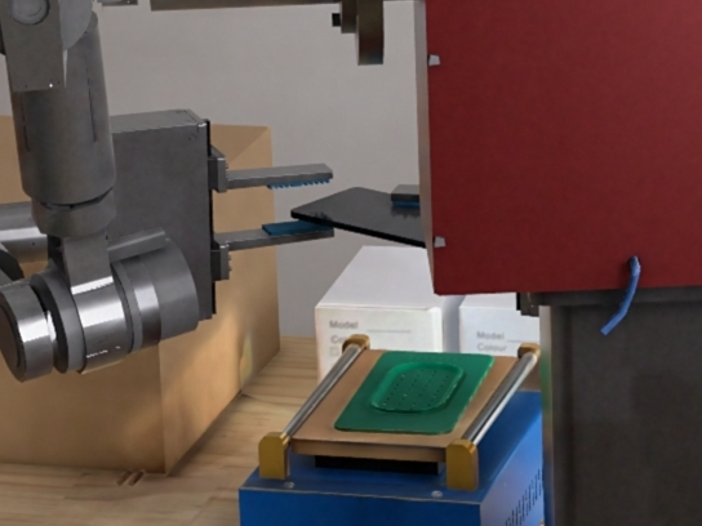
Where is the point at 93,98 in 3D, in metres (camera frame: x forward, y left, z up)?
(2.637, 0.158, 0.101)

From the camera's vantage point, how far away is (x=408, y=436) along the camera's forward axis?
116.23 inches

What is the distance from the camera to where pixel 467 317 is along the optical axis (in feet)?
10.780

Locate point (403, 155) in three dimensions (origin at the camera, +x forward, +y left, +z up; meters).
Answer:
(4.203, -0.051, 0.106)

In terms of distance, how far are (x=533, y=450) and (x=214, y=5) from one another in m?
0.633

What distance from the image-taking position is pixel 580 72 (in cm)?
247.5

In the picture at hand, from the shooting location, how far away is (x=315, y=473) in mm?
2961

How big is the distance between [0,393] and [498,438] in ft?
1.428

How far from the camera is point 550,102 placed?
8.134 feet

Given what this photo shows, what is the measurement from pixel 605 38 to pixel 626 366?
0.212 m

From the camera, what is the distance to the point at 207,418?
10.901ft

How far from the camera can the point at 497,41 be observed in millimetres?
2468

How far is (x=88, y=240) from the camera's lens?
8.842ft
